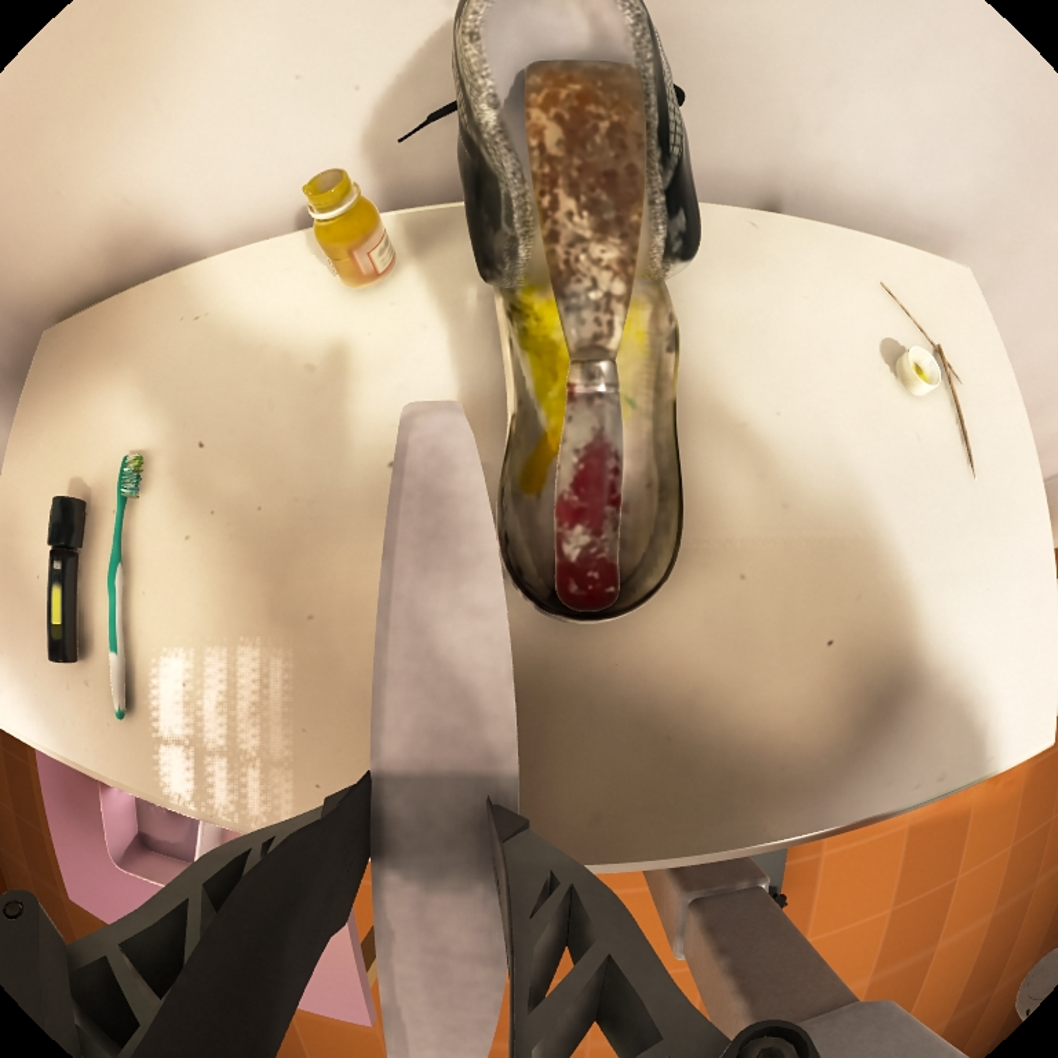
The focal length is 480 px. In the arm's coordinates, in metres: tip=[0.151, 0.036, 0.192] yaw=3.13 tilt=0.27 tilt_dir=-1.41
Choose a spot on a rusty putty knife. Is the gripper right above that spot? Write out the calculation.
Rusty putty knife: at (582, 161)
Where the gripper would land: (508, 700)
Error right in the picture ≈ 0.034 m
Error up in the picture ≈ 0.183 m
Picture right, in the arm's axes = (cos(yaw), sin(yaw)) = (cos(3.13), sin(3.13)) = (-1.000, 0.012)
Picture up, in the arm's axes = (-sin(yaw), cos(yaw)) = (-0.012, -1.000)
Move = error right · picture right + error up · picture up = 0.034 · (-1.000, 0.012) + 0.183 · (-0.012, -1.000) = (-0.036, -0.183) m
Target = tip + move = (0.151, 0.036) + (-0.036, -0.183) = (0.115, -0.147) m
Length of the move = √((-0.036)² + (-0.183)²) = 0.187 m
Lined up (within 0.02 m)? 0.187 ≥ 0.02, so no
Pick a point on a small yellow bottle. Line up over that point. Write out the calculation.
Small yellow bottle: at (338, 208)
Where the gripper would land: (508, 700)
Error right in the picture ≈ -0.093 m
Error up in the picture ≈ 0.253 m
Picture right, in the arm's axes = (cos(yaw), sin(yaw)) = (cos(3.13), sin(3.13)) = (-1.000, 0.012)
Picture up, in the arm's axes = (-sin(yaw), cos(yaw)) = (-0.012, -1.000)
Move = error right · picture right + error up · picture up = -0.093 · (-1.000, 0.012) + 0.253 · (-0.012, -1.000) = (0.090, -0.254) m
Target = tip + move = (0.151, 0.036) + (0.090, -0.254) = (0.241, -0.218) m
Length of the move = √(0.090² + (-0.254)²) = 0.269 m
Lined up before the move (within 0.02 m)? 0.269 ≥ 0.02, so no
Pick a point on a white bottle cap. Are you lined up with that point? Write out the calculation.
White bottle cap: at (926, 369)
Where the gripper would land: (508, 700)
Error right in the picture ≈ 0.288 m
Error up in the picture ≈ 0.195 m
Picture right, in the arm's axes = (cos(yaw), sin(yaw)) = (cos(3.13), sin(3.13)) = (-1.000, 0.012)
Picture up, in the arm's axes = (-sin(yaw), cos(yaw)) = (-0.012, -1.000)
Move = error right · picture right + error up · picture up = 0.288 · (-1.000, 0.012) + 0.195 · (-0.012, -1.000) = (-0.290, -0.192) m
Target = tip + move = (0.151, 0.036) + (-0.290, -0.192) = (-0.139, -0.156) m
Length of the move = √((-0.290)² + (-0.192)²) = 0.348 m
Lined up (within 0.02 m)? 0.348 ≥ 0.02, so no
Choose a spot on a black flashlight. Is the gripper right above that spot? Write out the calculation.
Black flashlight: at (72, 514)
Where the gripper would land: (508, 700)
Error right in the picture ≈ -0.318 m
Error up in the picture ≈ 0.093 m
Picture right, in the arm's axes = (cos(yaw), sin(yaw)) = (cos(3.13), sin(3.13)) = (-1.000, 0.012)
Picture up, in the arm's axes = (-sin(yaw), cos(yaw)) = (-0.012, -1.000)
Move = error right · picture right + error up · picture up = -0.318 · (-1.000, 0.012) + 0.093 · (-0.012, -1.000) = (0.317, -0.097) m
Target = tip + move = (0.151, 0.036) + (0.317, -0.097) = (0.468, -0.061) m
Length of the move = √(0.317² + (-0.097)²) = 0.332 m
Lined up (within 0.02 m)? 0.332 ≥ 0.02, so no
